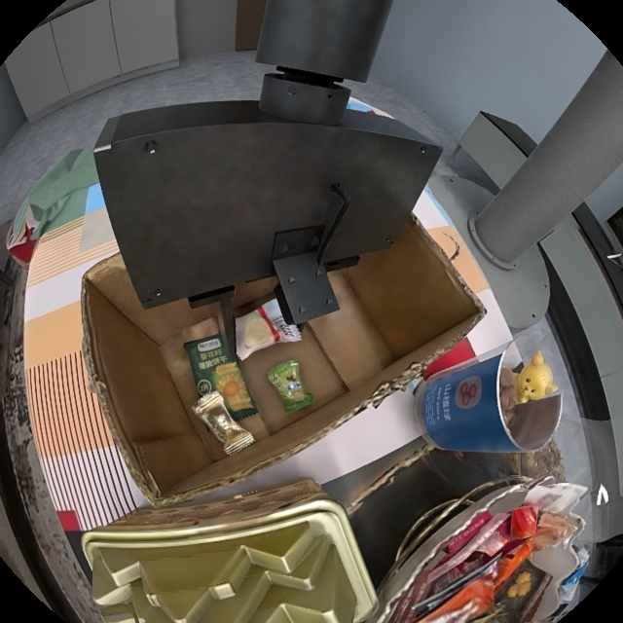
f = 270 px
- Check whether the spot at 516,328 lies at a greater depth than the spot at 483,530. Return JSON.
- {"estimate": true}
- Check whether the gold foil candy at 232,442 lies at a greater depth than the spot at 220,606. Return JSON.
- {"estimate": true}
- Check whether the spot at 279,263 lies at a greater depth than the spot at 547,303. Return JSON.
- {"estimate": false}
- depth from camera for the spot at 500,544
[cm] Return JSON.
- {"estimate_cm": 14.5}
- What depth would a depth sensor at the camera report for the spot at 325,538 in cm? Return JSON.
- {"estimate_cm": 13.6}
